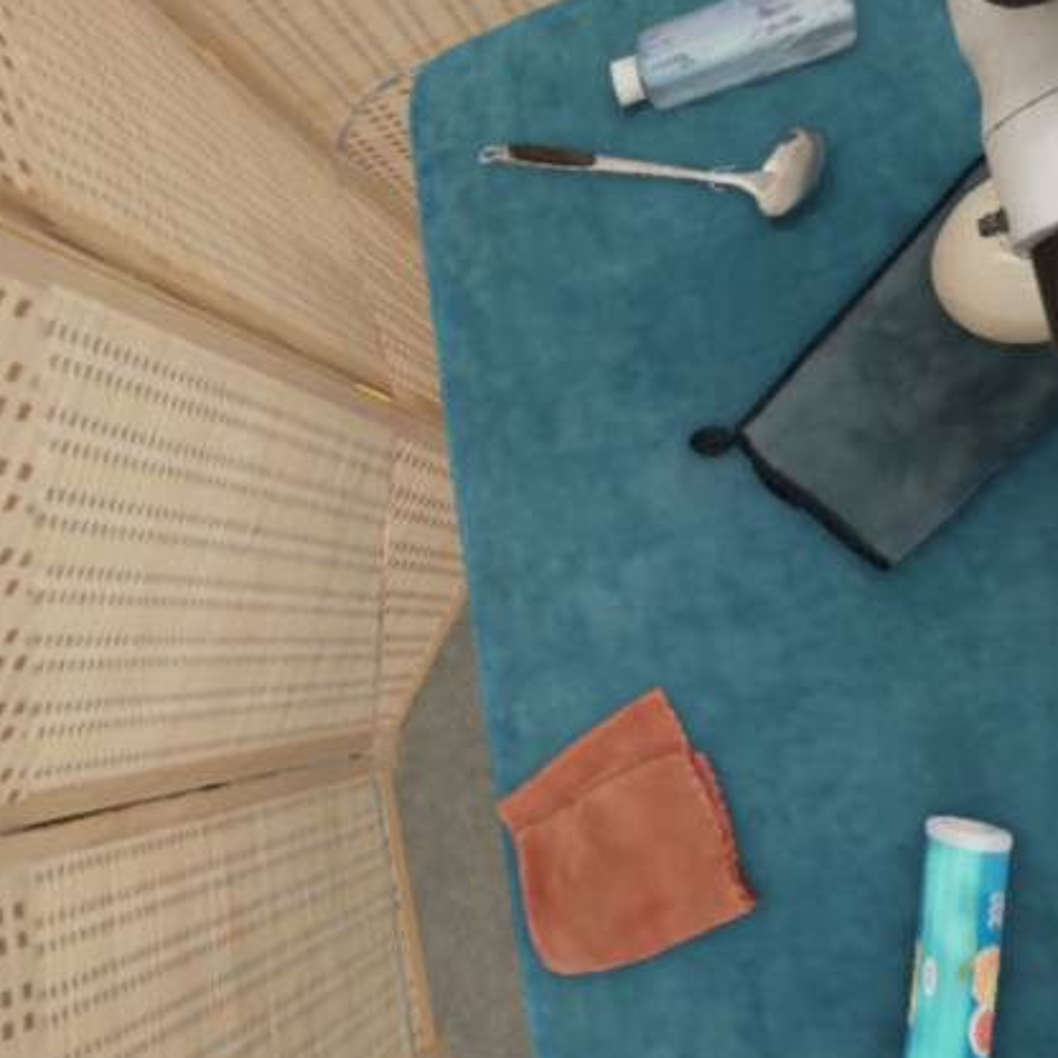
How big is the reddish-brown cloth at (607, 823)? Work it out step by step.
True size ≈ 15.6 cm
Opposite edges: (572, 743), (663, 948)
Size in the image = √((663 − 572)² + (948 − 743)²) = 224 px
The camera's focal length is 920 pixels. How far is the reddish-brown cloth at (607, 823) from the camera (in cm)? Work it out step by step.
Distance = focal length × true size ÷ size in the image = 920 × 15.6 ÷ 224 = 64.1 cm
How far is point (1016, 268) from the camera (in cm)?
57.7
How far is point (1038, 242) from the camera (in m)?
0.37
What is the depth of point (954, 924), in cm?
56.2
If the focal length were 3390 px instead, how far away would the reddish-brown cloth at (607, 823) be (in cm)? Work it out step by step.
Distance = focal length × true size ÷ size in the image = 3390 × 15.6 ÷ 224 = 236.1 cm
